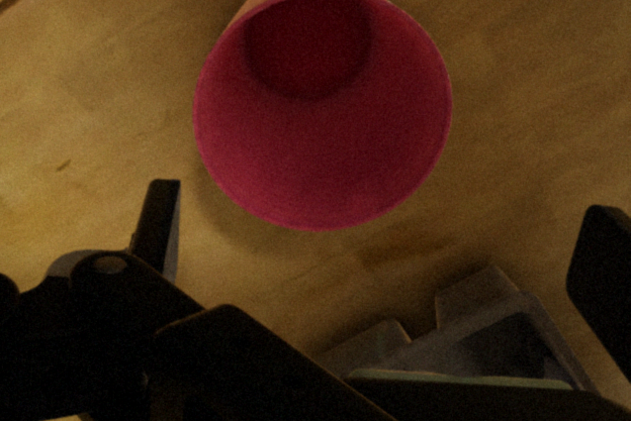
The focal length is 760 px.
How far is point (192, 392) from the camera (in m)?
0.091
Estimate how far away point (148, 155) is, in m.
0.321
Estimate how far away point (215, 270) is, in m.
0.348
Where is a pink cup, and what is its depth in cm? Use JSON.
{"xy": [300, 142], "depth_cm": 28.1}
